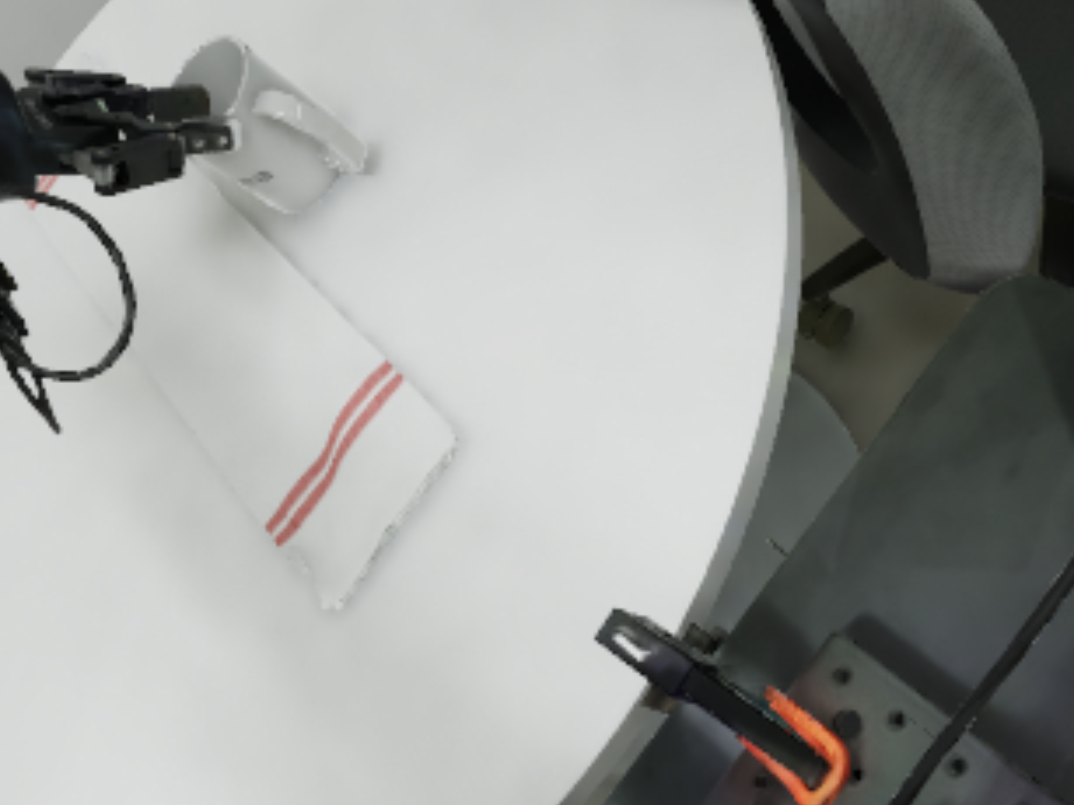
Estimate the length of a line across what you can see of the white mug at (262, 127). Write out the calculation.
Physical size ≈ 7.8 cm
Edge pixels: (226, 174), (296, 84)
Apparent size = √((296 - 226)² + (174 - 84)²) = 114 px
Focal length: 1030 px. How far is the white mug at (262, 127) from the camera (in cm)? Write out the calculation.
Distance = focal length · physical size / apparent size = 1030 · 7.8 / 114 = 70.5 cm
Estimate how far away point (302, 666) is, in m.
0.65
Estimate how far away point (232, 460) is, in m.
0.72
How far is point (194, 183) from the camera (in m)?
0.83
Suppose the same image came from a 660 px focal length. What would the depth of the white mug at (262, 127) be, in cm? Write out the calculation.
Distance = focal length · physical size / apparent size = 660 · 7.8 / 114 = 45.2 cm
